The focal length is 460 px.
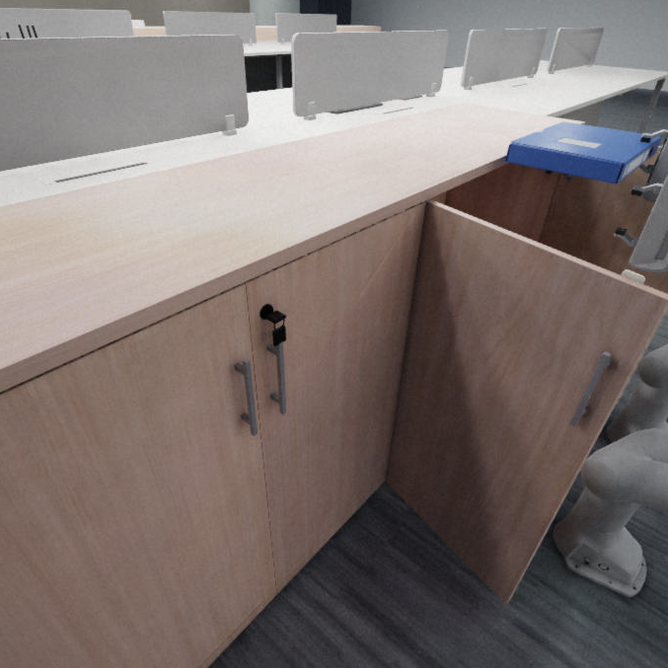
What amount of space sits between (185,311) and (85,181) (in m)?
0.954

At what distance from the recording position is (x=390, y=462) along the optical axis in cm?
127.0

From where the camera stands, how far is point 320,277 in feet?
2.289

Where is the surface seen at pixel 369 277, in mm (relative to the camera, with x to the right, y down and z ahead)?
(63, -99, 807)

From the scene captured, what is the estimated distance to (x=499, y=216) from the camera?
66.15 inches

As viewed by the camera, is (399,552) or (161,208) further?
(399,552)

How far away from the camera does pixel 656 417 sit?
139.5cm

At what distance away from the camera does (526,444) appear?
2.772 ft

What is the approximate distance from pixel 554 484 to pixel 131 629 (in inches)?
29.16

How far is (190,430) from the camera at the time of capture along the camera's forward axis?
2.016 feet

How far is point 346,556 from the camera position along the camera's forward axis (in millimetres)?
1177

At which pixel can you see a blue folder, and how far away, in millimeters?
[618, 156], 884 millimeters

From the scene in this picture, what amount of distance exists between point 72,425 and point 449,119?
1302 mm

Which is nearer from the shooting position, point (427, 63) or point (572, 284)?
point (572, 284)

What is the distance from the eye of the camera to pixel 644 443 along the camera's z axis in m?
1.003

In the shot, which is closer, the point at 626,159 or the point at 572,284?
the point at 572,284

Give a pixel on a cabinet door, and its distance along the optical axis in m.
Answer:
(482,460), 0.959 m

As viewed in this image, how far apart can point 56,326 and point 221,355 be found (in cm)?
19.8

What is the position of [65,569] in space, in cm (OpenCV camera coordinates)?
(-32.2, 28.3, 54.5)
